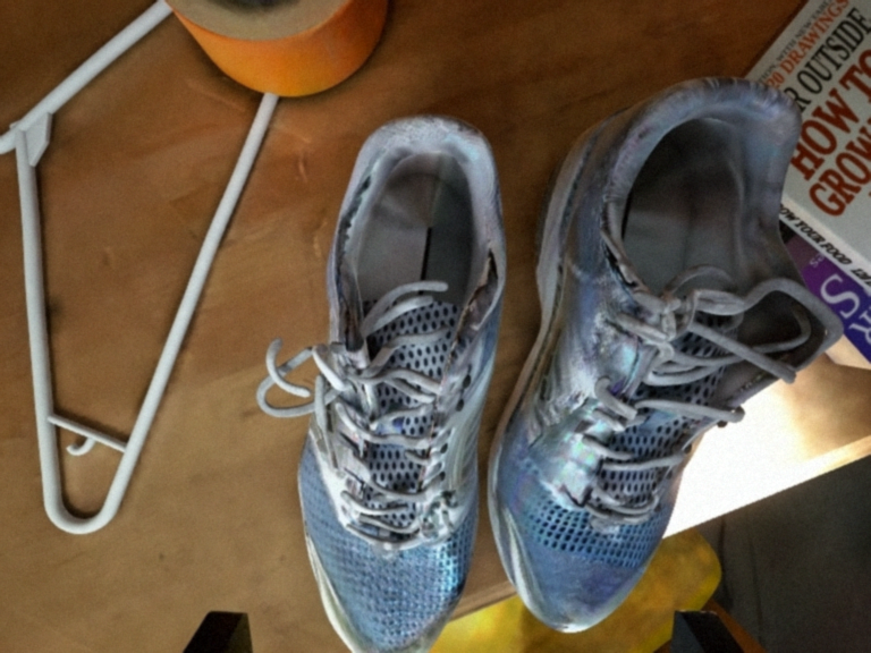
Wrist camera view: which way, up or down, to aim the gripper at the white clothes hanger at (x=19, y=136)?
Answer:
Up
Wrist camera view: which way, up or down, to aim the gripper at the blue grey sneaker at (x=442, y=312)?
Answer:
Up
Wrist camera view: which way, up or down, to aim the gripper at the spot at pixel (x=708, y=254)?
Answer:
Up
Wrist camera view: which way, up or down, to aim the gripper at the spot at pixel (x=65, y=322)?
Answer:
Up
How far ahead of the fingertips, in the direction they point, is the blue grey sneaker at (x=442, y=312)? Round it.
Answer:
Approx. 0.08 m
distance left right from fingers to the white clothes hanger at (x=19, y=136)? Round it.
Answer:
0.25 m left
